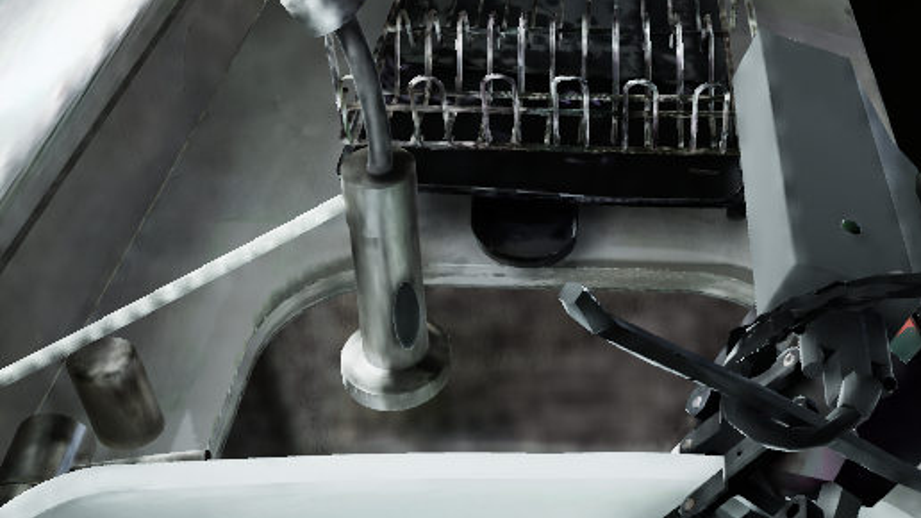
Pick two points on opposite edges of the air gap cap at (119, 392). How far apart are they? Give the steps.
Physical span ≈ 4.2 cm
Opposite edges: (84, 408), (149, 379)
Span in pixels = √((149 - 84)² + (408 - 379)²) = 71 px
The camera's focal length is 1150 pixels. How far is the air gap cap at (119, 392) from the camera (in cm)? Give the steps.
Depth = focal length · physical span / span in pixels = 1150 · 4.2 / 71 = 68.0 cm
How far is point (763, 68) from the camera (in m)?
0.372
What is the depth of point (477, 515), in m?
0.438
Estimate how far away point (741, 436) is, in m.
0.428
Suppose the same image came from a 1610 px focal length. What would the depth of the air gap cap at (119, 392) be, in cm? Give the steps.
Depth = focal length · physical span / span in pixels = 1610 · 4.2 / 71 = 95.2 cm
